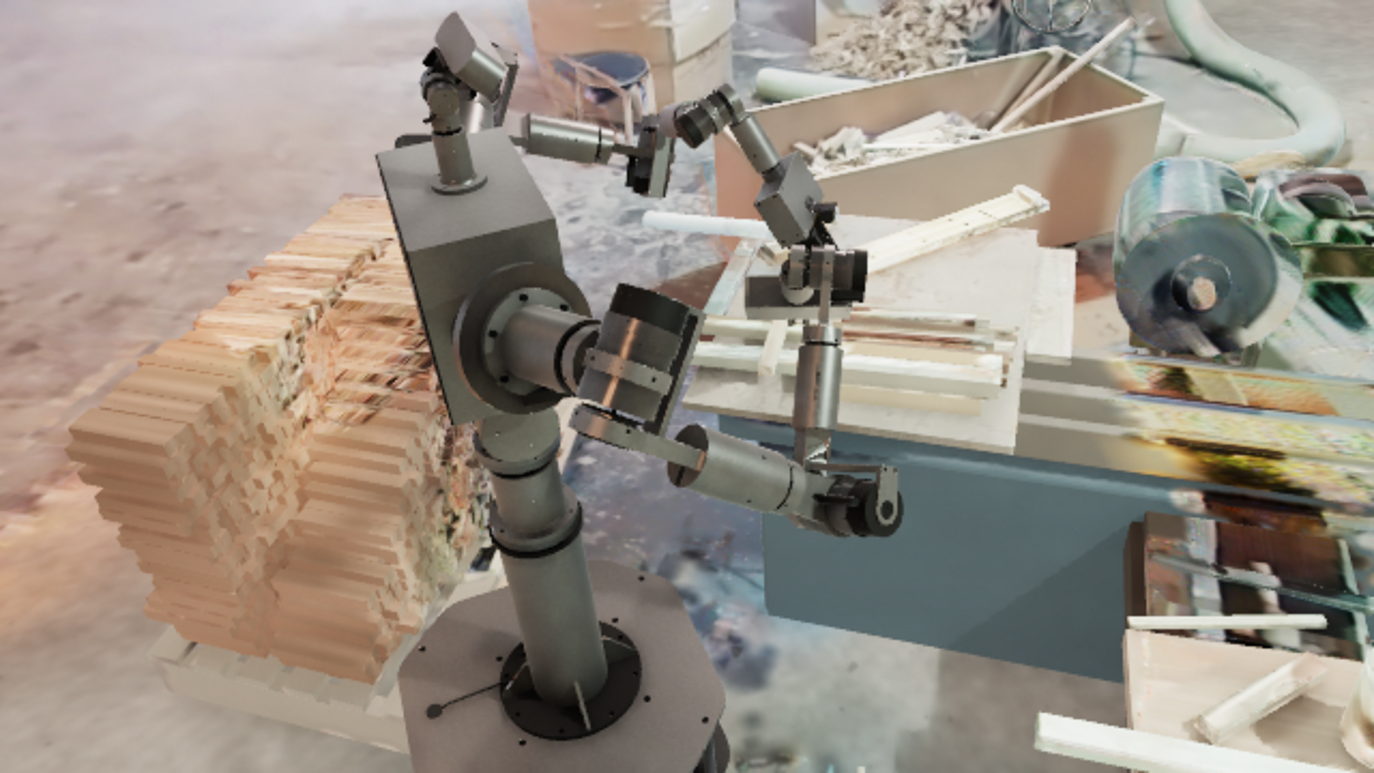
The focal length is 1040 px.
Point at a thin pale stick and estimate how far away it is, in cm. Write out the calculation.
Position in the image: (1231, 621)
Edge pixels: (1127, 623), (1326, 621)
Apparent size = sqrt((1326 - 1127)**2 + (623 - 621)**2) = 199 px
Physical size ~ 29.3 cm
Depth = focal length * physical size / apparent size = 1040 * 29.3 / 199 = 153.1 cm
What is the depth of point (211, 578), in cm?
201.5
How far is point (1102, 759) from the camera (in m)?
1.418
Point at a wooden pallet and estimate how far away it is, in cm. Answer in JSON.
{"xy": [252, 679], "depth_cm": 210.9}
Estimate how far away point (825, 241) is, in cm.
160.5
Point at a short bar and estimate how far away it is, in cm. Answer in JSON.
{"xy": [1265, 688], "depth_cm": 146.5}
